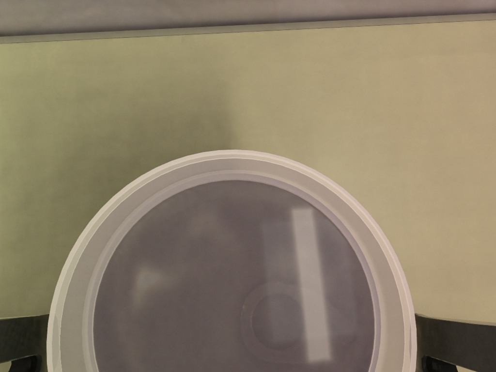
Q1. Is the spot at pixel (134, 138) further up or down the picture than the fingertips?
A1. up

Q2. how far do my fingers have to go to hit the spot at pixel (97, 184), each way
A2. left by 6.1 cm, up by 3.8 cm, forward by 6.1 cm

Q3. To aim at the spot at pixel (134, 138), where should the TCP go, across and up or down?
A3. left by 4.6 cm, up by 5.9 cm

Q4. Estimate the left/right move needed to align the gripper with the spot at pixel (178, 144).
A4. left by 2.6 cm

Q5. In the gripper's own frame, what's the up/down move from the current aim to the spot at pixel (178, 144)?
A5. up by 5.6 cm

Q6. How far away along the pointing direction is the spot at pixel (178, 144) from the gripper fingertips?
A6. approximately 6.5 cm

